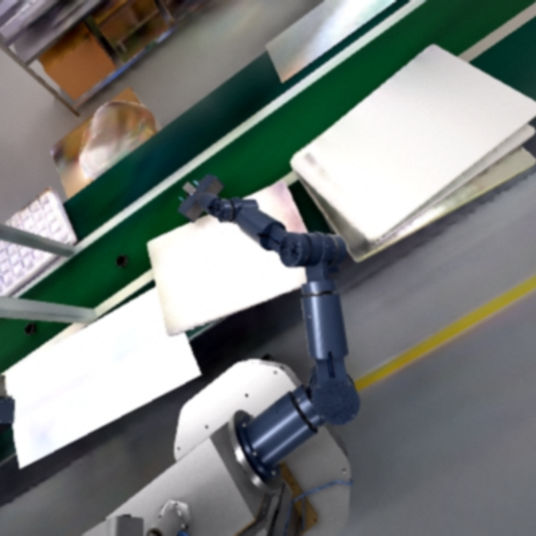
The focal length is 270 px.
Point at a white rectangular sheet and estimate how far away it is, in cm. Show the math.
Location: (46, 409)
Edges: (69, 336), (113, 420)
Size in pixels = √((113 − 69)² + (420 − 336)²) = 95 px
Actual size ≈ 34.4 cm
Depth = focal length × actual size ÷ size in pixels = 270 × 34.4 ÷ 95 = 97.8 cm
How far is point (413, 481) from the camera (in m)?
1.143
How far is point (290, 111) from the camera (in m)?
0.993
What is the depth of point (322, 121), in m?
0.948
